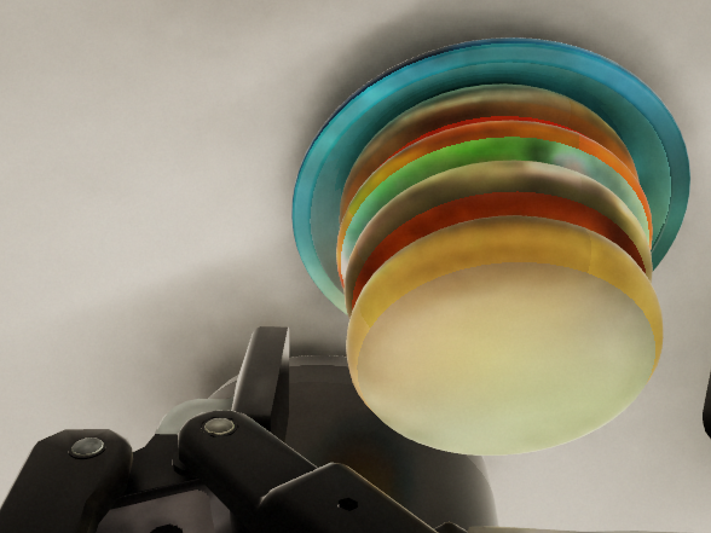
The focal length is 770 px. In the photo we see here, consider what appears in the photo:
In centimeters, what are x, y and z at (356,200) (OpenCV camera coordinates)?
(0.0, -1.5, 17.4)

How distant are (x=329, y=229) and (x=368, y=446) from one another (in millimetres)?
61

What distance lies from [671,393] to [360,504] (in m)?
0.195

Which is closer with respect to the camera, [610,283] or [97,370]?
[610,283]

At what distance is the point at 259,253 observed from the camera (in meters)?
0.224

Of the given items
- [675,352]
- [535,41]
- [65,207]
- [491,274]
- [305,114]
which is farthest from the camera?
[675,352]

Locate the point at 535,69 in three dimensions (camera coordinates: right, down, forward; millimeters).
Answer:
(40, -44, 173)

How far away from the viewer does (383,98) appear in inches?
6.83

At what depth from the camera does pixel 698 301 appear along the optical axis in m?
0.230

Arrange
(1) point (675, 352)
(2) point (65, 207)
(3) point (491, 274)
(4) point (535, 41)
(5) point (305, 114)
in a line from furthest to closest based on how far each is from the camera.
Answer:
1. (1) point (675, 352)
2. (2) point (65, 207)
3. (5) point (305, 114)
4. (4) point (535, 41)
5. (3) point (491, 274)

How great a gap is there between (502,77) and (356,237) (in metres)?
0.051

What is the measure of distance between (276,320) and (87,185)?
0.227 feet

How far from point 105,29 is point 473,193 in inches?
3.81

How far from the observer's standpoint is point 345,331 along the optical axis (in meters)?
0.243

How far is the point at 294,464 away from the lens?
0.106m

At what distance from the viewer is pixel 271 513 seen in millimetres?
94

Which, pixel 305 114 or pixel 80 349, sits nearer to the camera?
pixel 305 114

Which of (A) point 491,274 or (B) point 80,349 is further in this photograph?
(B) point 80,349

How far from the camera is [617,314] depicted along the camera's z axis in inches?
5.61

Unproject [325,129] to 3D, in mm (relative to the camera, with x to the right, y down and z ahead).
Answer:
(-7, -32, 179)

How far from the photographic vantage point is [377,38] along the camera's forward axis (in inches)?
7.13

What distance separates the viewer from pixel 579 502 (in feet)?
0.975

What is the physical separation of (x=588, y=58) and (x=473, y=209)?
1.77 inches
